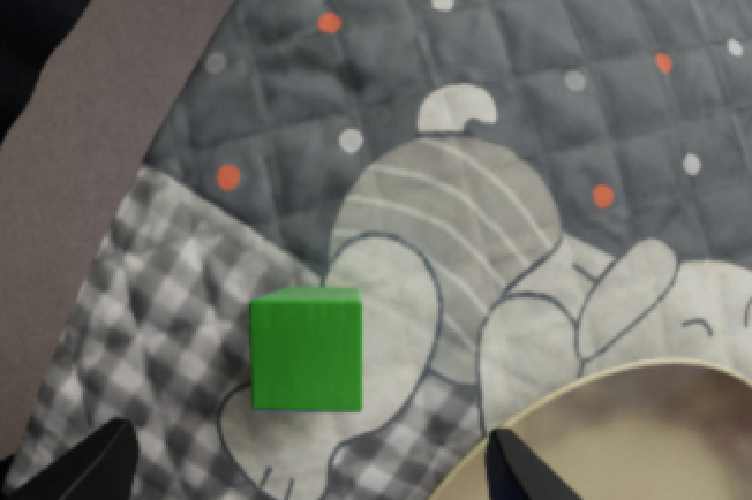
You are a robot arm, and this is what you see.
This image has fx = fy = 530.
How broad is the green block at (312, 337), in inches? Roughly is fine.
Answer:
Approximately 1 inch.
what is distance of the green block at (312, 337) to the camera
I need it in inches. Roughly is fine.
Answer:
About 5 inches.
